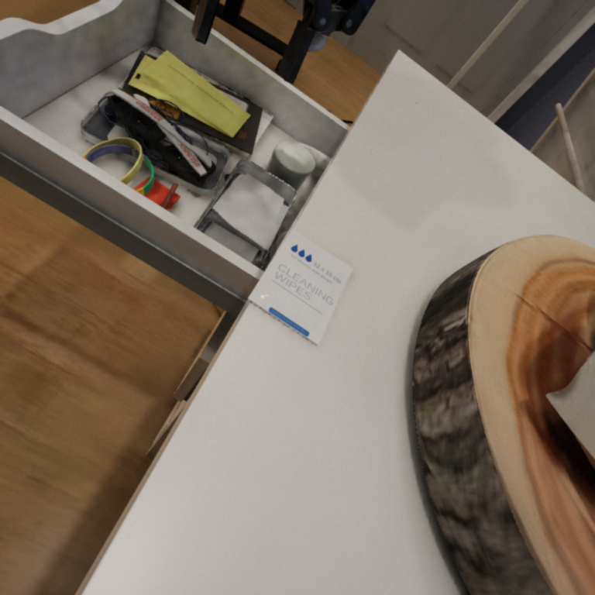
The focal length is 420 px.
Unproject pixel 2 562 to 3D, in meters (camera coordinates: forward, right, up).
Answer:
(0.708, -0.494, -0.443)

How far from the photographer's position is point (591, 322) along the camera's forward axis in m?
0.30

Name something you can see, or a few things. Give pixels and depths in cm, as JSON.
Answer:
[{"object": "cleaning wipes packet", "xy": [309, 282], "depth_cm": 29.4}, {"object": "flat yellow paper", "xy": [180, 80], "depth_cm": 52.9}, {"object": "black sunglasses", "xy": [195, 160], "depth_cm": 45.8}]

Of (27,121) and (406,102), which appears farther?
(406,102)

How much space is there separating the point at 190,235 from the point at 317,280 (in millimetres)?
140

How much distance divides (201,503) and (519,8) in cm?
133.8

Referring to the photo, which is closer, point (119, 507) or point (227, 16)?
point (119, 507)

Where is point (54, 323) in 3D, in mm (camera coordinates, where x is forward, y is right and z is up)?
(927, -532, -57)

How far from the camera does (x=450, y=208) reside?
0.43m

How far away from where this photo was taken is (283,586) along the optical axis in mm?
198

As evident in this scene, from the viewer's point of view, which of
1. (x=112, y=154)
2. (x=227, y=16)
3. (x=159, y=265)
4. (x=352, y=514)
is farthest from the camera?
(x=227, y=16)

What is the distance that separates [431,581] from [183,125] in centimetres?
50.1

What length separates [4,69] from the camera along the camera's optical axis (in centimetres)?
36.8

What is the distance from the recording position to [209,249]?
379mm

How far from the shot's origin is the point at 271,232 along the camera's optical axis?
48.6cm

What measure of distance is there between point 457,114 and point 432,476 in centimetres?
48.4

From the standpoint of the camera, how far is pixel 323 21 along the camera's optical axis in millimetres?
286

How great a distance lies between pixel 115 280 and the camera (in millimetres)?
1038
